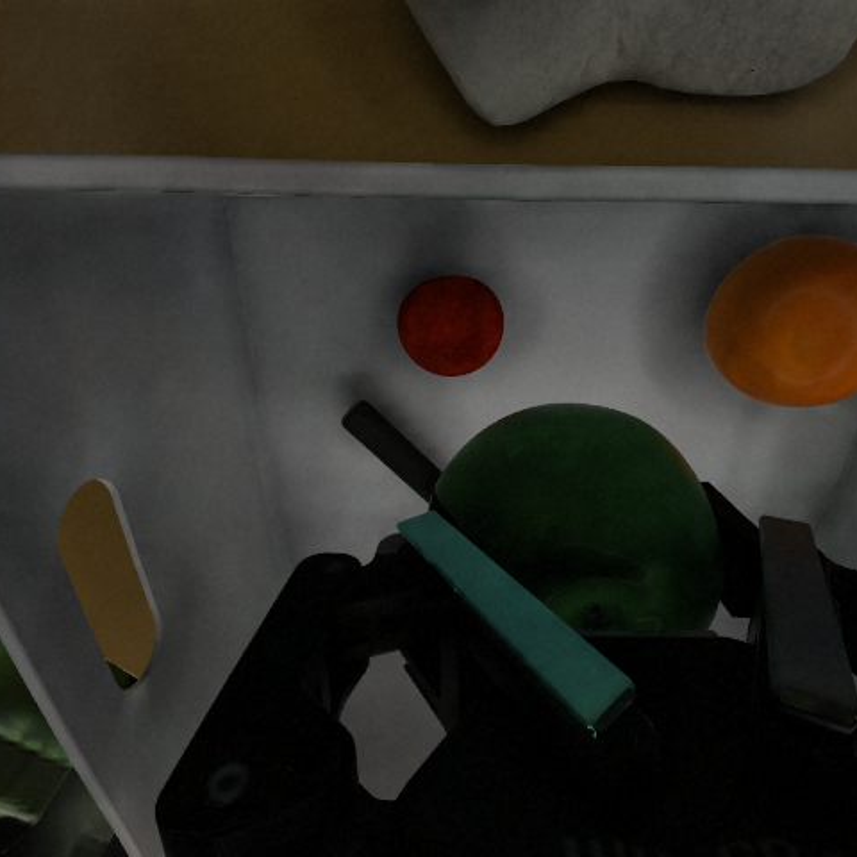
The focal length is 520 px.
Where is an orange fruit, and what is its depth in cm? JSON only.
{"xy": [798, 304], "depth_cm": 20.4}
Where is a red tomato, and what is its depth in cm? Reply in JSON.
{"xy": [434, 311], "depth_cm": 22.1}
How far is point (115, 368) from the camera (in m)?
0.18
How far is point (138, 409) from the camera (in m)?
0.20
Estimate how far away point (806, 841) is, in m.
0.06
